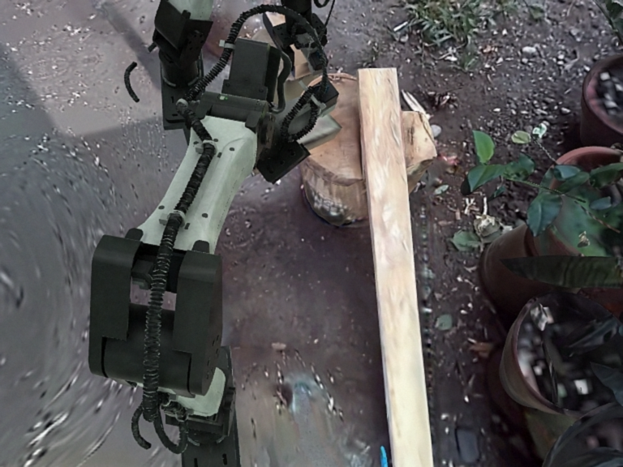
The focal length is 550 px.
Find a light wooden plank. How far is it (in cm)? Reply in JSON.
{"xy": [398, 254], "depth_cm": 96.6}
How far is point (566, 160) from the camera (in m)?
0.890
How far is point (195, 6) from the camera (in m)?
0.884
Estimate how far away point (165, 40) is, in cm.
96.4
